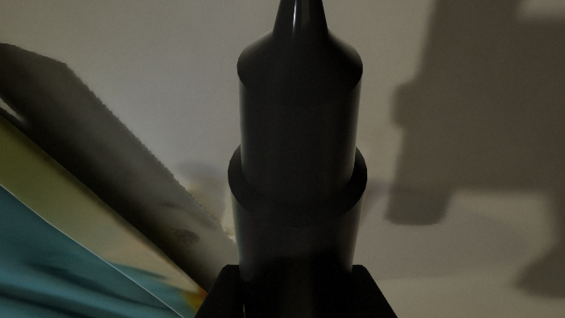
| depth to the black marker pen at <297, 76> (millimetres) | 56 |
| nearest pick (the surface at <431, 307>, the surface at <402, 152>) | surface at <402, 152> |
| camera-to-surface at <382, 282> distance (millimetres) | 253 |
| less depth (the surface at <327, 312> vs the surface at <96, 216>) | surface at <327, 312> |
| the surface at <257, 224> depth from viewpoint (millimetres) | 70 |
| depth at the surface at <283, 44> (millimetres) | 56 |
| distance the surface at <431, 307> to the black marker pen at <297, 76> (millimetres) | 245 |
